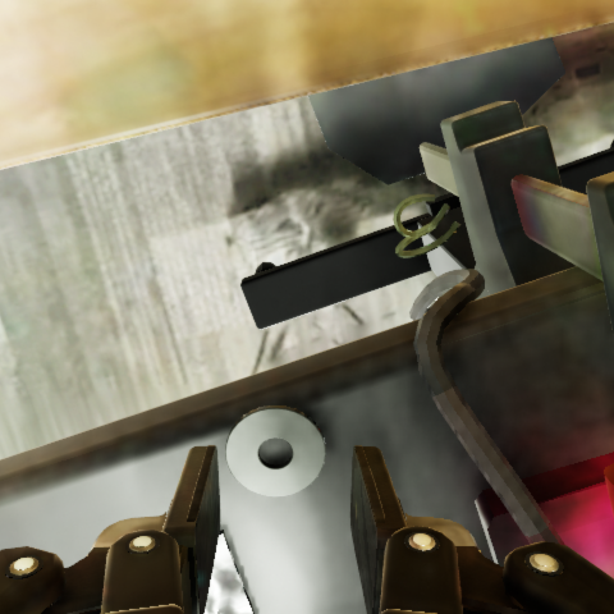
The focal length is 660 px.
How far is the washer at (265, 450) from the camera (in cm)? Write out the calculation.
Physical size ≈ 2.5 cm
Opposite edges: (225, 450), (325, 450)
Size in pixels = 325 - 225 = 100 px
Depth = focal length × physical size / size in pixels = 660 × 2.5 / 100 = 16.5 cm
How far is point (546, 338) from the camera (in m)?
0.156
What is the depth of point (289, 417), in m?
0.160
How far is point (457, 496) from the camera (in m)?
0.170
